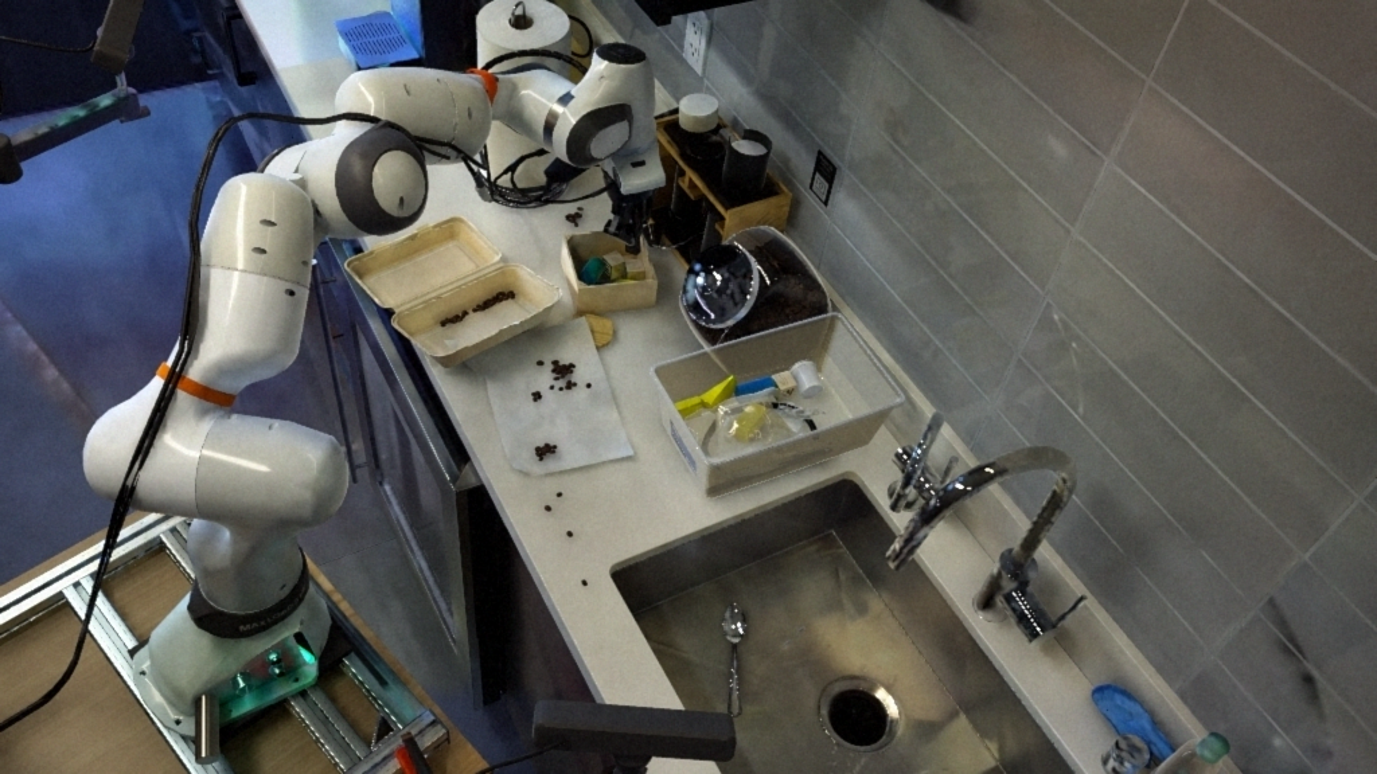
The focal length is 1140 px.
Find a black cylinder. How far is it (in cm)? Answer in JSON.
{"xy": [742, 179], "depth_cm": 175.3}
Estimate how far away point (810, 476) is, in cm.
167.9
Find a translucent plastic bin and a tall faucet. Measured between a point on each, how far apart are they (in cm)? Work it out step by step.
Translucent plastic bin: pixel (847, 413), depth ≈ 176.6 cm
Tall faucet: pixel (999, 587), depth ≈ 149.2 cm
Difference across the image ≈ 27.4 cm
Depth difference = 176.6 - 149.2 = 27.4 cm
Total distance = √(difference across the image² + depth difference²) = √(27.4² + 27.4²) = 38.7 cm
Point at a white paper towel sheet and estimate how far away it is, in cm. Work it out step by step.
Location: (557, 418)
Edge pixels: (496, 422), (607, 383)
Apparent size = √((607 - 496)² + (422 - 383)²) = 118 px
Actual size ≈ 18.2 cm
Distance from the camera = focal length × actual size / apparent size = 1140 × 18.2 / 118 = 175.8 cm
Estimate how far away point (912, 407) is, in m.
1.68
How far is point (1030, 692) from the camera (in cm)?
148.3
